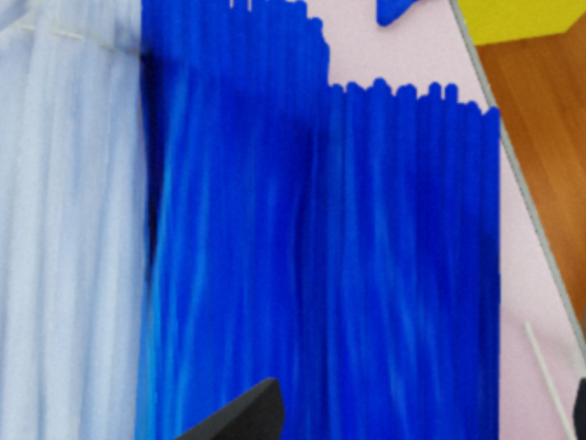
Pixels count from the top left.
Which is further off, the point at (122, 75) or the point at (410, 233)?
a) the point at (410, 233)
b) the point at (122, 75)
b) the point at (122, 75)
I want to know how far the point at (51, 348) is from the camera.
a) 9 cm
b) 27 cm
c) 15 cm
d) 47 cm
c) 15 cm
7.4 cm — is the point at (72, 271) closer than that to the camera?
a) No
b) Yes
a) No
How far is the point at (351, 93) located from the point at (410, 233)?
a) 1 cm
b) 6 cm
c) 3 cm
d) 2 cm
b) 6 cm
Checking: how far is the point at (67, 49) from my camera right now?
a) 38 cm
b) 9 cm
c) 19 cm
c) 19 cm
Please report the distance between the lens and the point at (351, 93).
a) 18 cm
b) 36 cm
a) 18 cm
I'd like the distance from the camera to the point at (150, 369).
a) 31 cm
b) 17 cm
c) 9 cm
b) 17 cm
